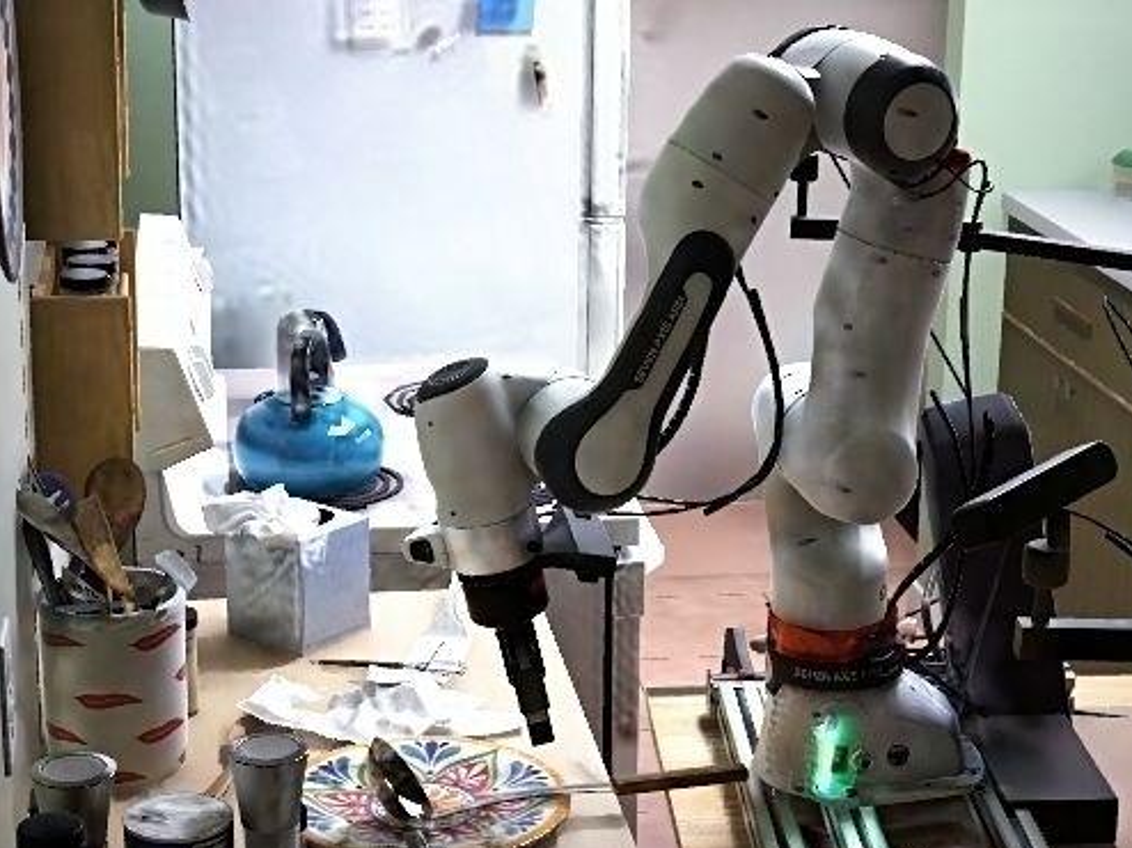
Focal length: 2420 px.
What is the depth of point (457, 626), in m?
2.67
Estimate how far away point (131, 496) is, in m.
2.34
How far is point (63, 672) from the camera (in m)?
2.25
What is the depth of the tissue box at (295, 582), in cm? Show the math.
True size ≈ 18.9 cm
Opposite edges: (279, 483), (307, 655)
Size in the image = sqrt((307 - 279)^2 + (655 - 483)^2) = 174 px
Distance = focal length * true size / size in the image = 2420 * 18.9 / 174 = 262.9 cm
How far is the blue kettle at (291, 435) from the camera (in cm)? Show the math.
True size ≈ 17.2 cm
Opposite edges: (238, 470), (350, 397)
Size in the image = sqrt((350 - 238)^2 + (470 - 397)^2) = 134 px
Distance = focal length * true size / size in the image = 2420 * 17.2 / 134 = 310.6 cm
